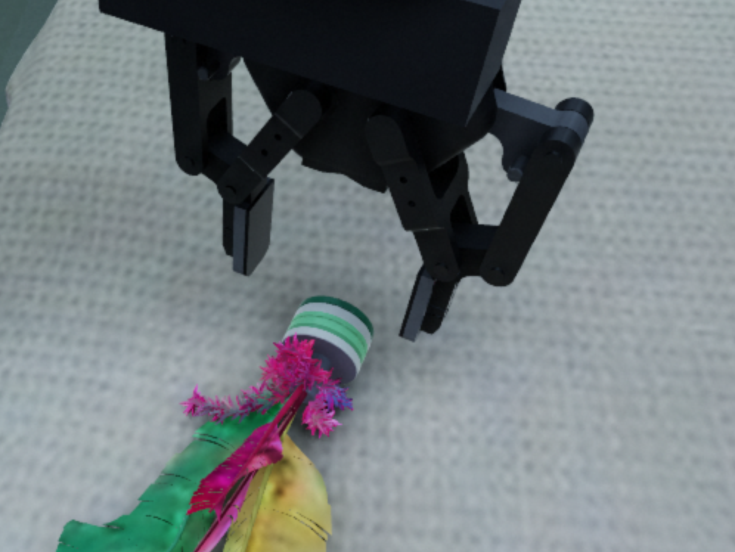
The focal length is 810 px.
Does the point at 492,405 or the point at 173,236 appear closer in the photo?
the point at 492,405

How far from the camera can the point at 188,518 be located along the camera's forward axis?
31.1cm

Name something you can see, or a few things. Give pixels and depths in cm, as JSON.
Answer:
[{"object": "colourful feather shuttlecock", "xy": [335, 331], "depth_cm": 34.5}]

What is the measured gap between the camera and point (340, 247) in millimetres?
428

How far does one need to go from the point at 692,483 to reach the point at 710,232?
0.152 meters

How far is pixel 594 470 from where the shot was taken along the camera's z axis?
0.360m

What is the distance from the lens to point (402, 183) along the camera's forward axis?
270mm

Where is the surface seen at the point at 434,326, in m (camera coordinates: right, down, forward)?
(0.024, 0.020, 0.319)

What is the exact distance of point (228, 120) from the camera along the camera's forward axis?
313mm

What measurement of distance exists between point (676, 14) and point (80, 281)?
1.385ft

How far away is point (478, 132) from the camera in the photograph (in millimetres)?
258

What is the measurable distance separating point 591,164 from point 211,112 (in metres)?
0.251

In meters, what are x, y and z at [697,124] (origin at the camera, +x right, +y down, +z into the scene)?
(0.184, -0.083, 0.517)

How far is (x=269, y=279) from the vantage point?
409 mm

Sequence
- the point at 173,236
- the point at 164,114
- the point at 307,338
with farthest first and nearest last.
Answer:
the point at 164,114, the point at 173,236, the point at 307,338

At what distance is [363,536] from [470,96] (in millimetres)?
210

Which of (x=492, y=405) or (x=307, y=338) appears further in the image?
(x=492, y=405)

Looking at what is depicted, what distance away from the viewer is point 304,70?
18.3 centimetres
